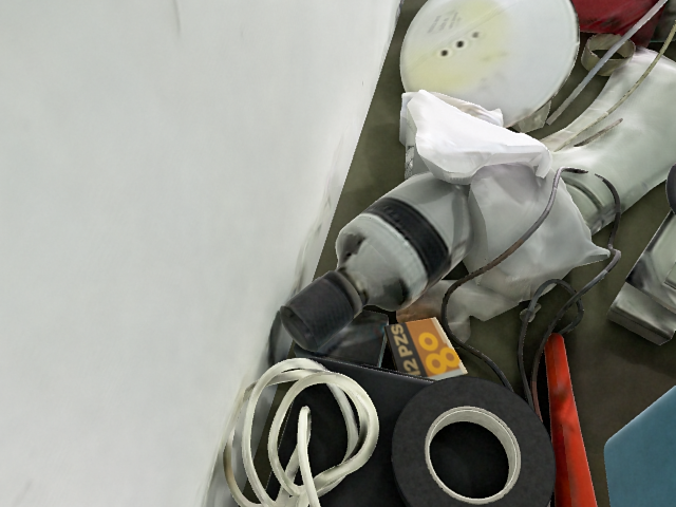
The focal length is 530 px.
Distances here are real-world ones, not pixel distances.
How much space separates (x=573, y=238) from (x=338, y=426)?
0.679 feet

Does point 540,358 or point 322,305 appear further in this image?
point 540,358

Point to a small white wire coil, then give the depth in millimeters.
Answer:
(370, 429), 265 millimeters

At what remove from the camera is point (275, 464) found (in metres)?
0.26

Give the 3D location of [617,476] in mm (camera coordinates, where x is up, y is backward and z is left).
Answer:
(-75, -177, -93)

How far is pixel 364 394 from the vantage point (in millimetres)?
275

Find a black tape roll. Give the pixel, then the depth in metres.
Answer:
(534,454), 0.262 metres

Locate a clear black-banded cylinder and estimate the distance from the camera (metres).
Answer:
(391,258), 0.337 metres

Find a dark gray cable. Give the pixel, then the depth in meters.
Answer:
(576, 297), 0.356 meters

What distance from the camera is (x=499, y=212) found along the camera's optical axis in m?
0.35

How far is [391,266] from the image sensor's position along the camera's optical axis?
13.28 inches

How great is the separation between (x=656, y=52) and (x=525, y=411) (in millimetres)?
429

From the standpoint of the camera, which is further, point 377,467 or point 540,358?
point 540,358

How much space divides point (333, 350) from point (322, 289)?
4.4 cm

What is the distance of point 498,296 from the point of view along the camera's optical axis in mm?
390

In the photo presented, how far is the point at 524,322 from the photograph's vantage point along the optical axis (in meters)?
0.37

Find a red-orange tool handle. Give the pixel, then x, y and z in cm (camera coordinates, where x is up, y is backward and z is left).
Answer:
(562, 410), at (-9.7, -32.7, -13.9)

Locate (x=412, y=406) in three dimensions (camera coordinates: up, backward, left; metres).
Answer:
(-0.081, -0.281, -0.040)

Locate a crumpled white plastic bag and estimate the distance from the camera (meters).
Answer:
(527, 176), 0.369 meters

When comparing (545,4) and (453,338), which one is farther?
(545,4)

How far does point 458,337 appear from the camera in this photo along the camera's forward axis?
0.38 meters

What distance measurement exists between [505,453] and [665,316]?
163 mm

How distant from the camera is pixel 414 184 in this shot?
1.223ft
